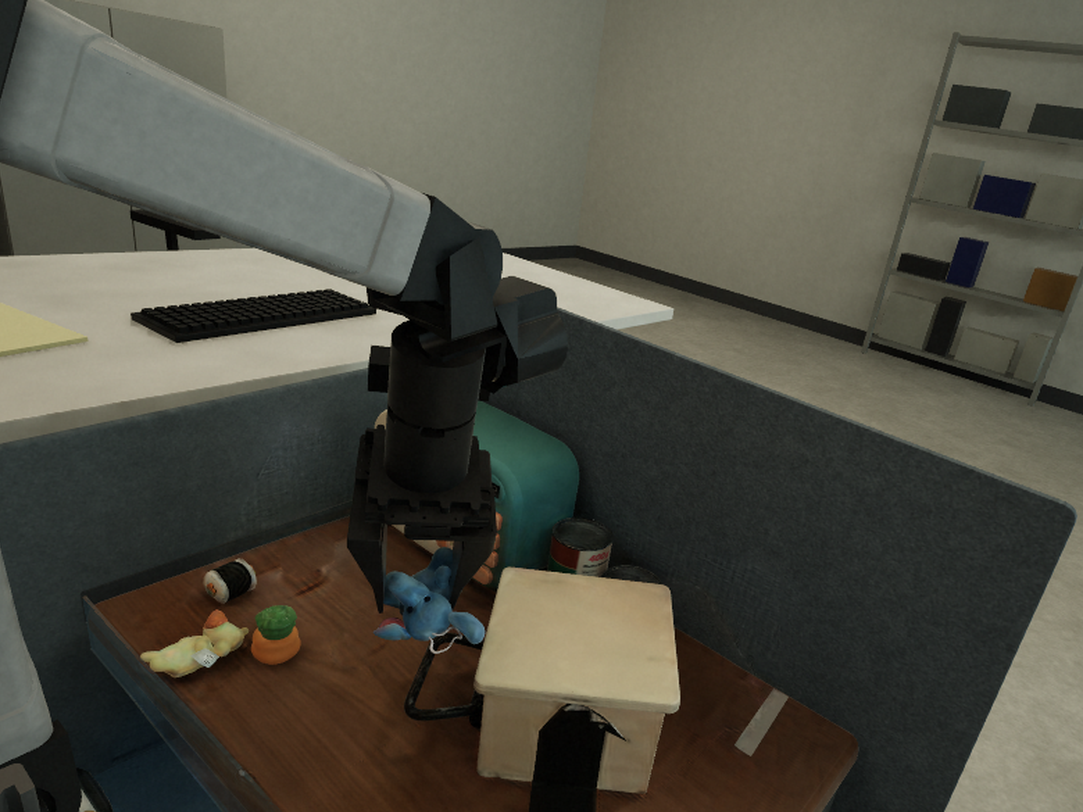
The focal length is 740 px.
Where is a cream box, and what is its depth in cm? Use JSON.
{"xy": [590, 641], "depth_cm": 57.6}
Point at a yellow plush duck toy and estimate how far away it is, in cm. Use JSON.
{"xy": [178, 657], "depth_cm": 60.0}
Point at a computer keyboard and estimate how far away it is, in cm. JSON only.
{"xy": [264, 315], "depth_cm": 121.5}
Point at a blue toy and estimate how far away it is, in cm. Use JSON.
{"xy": [422, 625], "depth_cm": 52.1}
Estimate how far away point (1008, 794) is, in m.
1.511
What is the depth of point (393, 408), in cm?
46.9
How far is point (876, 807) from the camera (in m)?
0.679
